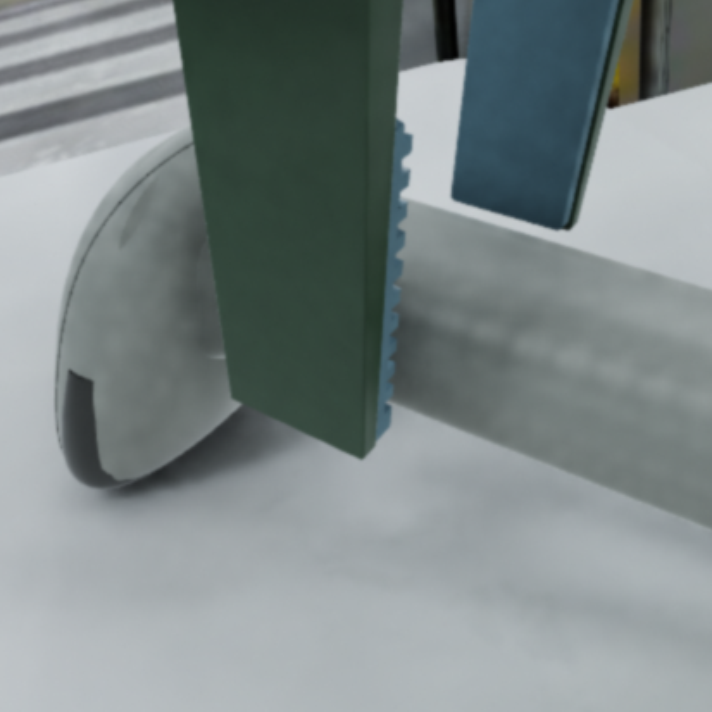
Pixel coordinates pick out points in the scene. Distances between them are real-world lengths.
**Question:** What's the as-the-crow-flies distance from the spot at (671, 518) to the spot at (200, 640)? Spell it out.
**Answer:** Three inches

**Question:** Am I right that the spot at (680, 261) is closer to the camera than the spot at (447, 452), or not?
**Answer:** Nope

**Question:** How far does the spot at (407, 535) sit from the spot at (680, 261)? Spell it out.
**Answer:** Five inches

**Question:** What's the range from the camera to the spot at (238, 678)? Spell it out.
**Answer:** Five inches

**Question:** Estimate the distance between the camera and the spot at (200, 640). Spell it out.
**Answer:** Six inches

**Question:** Please compute the straight-line distance between the spot at (238, 678) and the spot at (447, 452). Spell it out.
**Answer:** Three inches

**Question:** Depth of the spot at (671, 518) from the viewer? Spell it out.
**Answer:** Six inches

**Question:** Tell me the distance from the camera to the spot at (407, 535). Spell it out.
**Answer:** Six inches

